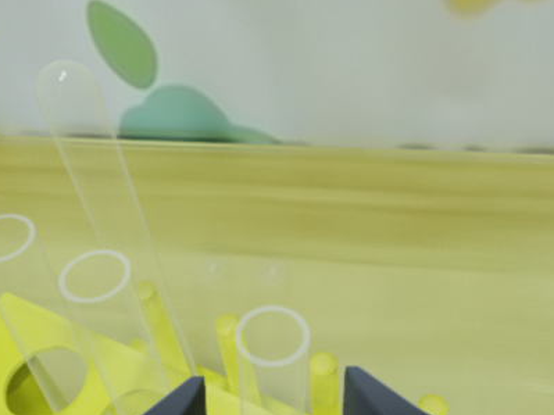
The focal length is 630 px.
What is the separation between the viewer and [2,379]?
0.171 meters

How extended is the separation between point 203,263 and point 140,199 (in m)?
0.064

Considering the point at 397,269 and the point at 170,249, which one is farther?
the point at 170,249

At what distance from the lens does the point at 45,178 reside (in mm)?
374

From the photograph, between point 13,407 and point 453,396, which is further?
point 453,396

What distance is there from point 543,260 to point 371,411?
231 mm

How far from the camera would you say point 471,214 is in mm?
323

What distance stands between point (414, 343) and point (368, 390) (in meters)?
0.176

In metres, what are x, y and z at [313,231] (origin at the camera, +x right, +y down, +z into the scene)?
(0.019, 0.013, 0.324)

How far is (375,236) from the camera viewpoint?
318mm

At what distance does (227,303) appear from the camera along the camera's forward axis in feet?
0.970

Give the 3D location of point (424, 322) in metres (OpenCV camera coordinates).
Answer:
(0.066, 0.052, 0.278)

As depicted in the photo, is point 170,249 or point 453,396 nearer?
point 453,396

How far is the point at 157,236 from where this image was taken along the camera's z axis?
1.086ft

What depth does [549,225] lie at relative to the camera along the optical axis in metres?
0.313

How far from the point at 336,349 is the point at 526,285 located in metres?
0.094

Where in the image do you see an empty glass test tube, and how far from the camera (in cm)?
[100, 281], 13.4 cm

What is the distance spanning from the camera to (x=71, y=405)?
0.163 metres
